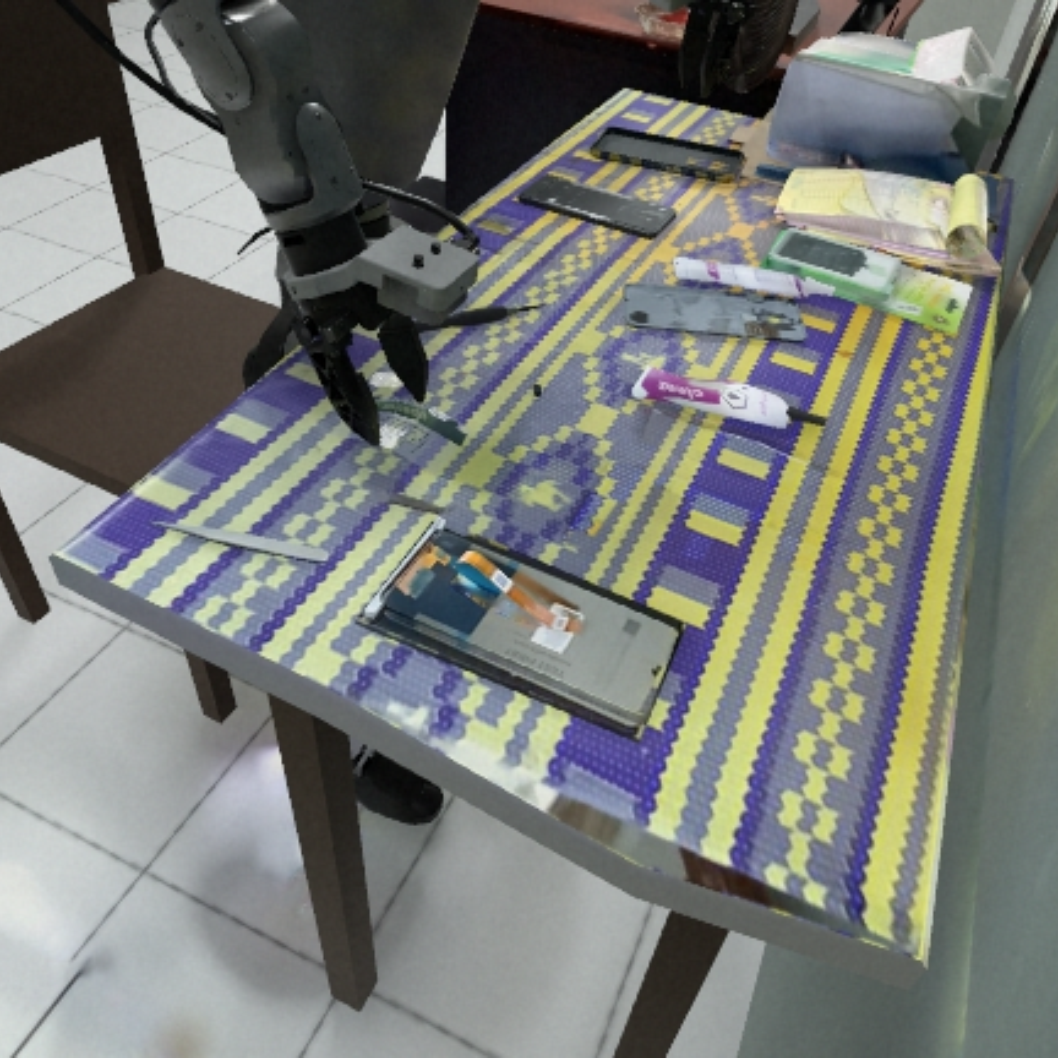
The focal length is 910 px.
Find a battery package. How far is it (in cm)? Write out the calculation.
Position in the image: (929, 302)
Edge pixels: (771, 245), (964, 309)
Span in the image = √((964 - 771)² + (309 - 245)²) = 203 px
Real span ≈ 19.1 cm
Depth = focal length × real span / span in the image = 910 × 19.1 / 203 = 85.6 cm
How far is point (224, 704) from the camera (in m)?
1.357
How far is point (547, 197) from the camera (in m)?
0.967
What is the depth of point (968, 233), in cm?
89.3
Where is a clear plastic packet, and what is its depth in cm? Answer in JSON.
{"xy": [429, 442], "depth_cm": 61.1}
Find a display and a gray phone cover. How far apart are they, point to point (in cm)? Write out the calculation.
Display: at (456, 579), depth ≈ 55.3 cm
Gray phone cover: at (740, 314), depth ≈ 82.4 cm
Difference in the image plane ≈ 32.3 cm
Depth difference = 82.4 - 55.3 = 27.1 cm
Distance = √(difference in the image plane² + depth difference²) = √(32.3² + 27.1²) = 42.2 cm
